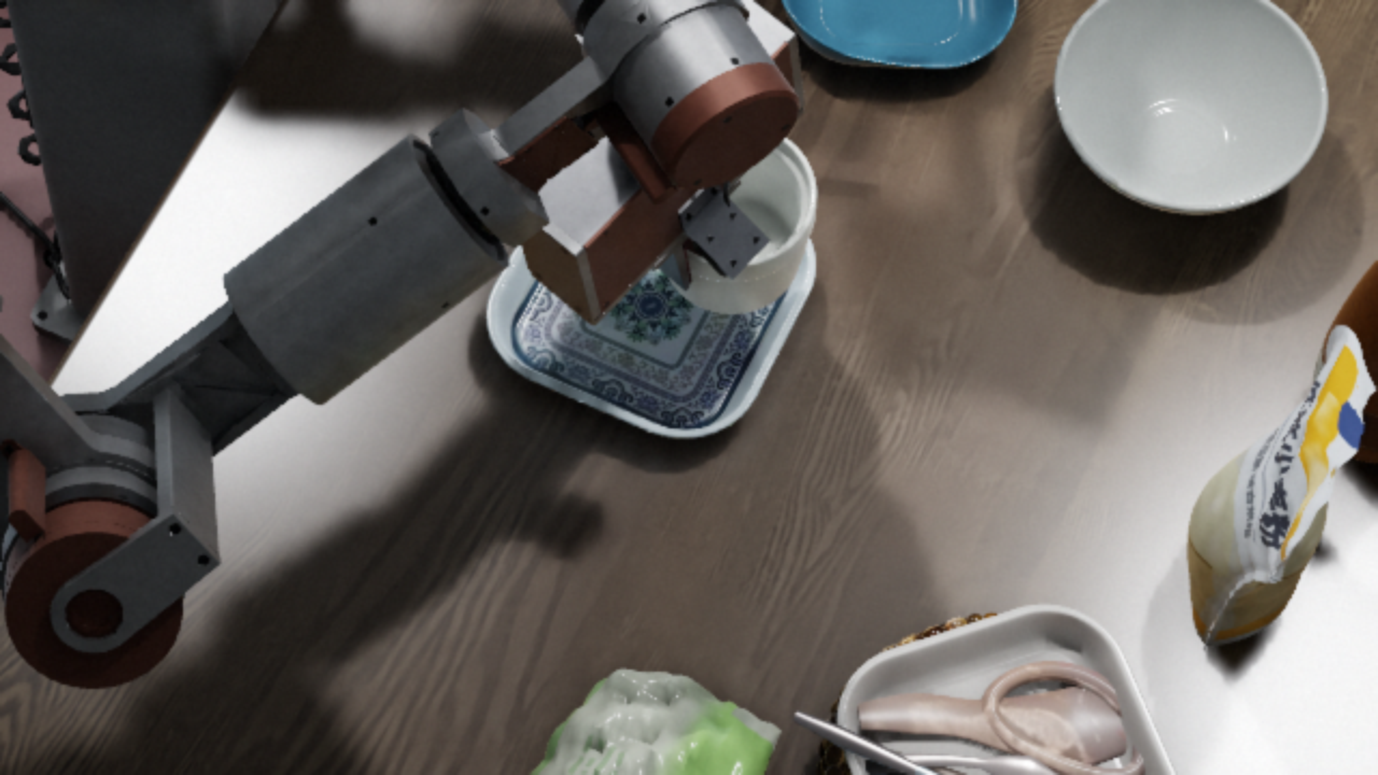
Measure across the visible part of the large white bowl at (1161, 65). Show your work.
Actual span ≈ 14.3 cm
Edge pixels: (1057, 107), (1328, 107)
Span in pixels = 1328 - 1057 = 271 px
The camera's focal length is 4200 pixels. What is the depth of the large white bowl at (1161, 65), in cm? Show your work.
Distance = focal length · actual span / span in pixels = 4200 · 14.3 / 271 = 221.6 cm
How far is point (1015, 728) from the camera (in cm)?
207.4
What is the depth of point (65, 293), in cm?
267.3
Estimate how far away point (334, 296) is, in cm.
181.1
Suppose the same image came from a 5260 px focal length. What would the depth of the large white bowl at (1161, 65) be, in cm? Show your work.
Distance = focal length · actual span / span in pixels = 5260 · 14.3 / 271 = 277.6 cm
